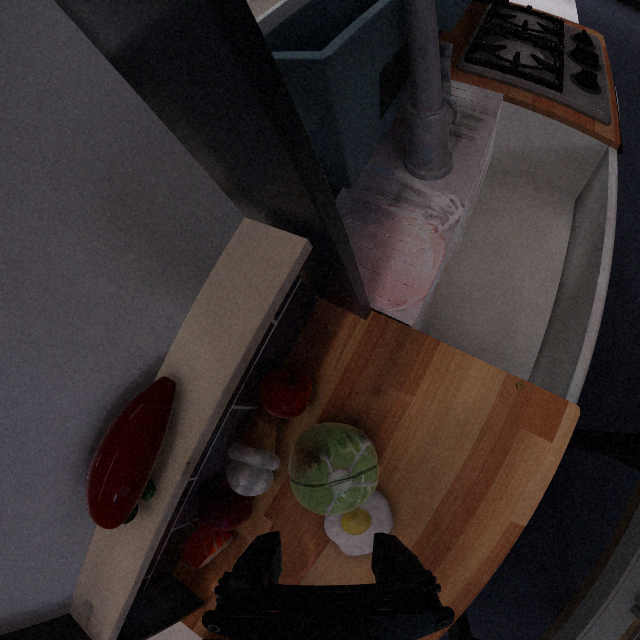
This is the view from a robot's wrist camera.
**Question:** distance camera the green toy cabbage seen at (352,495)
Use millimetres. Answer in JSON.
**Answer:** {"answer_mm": 180}

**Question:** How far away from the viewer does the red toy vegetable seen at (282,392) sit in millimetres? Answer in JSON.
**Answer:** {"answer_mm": 227}

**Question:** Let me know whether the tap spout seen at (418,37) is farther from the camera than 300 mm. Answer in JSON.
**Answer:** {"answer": false}

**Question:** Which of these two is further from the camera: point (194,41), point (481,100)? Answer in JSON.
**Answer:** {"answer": "point (481,100)"}

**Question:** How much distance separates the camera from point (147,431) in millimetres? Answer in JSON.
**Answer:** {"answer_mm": 121}

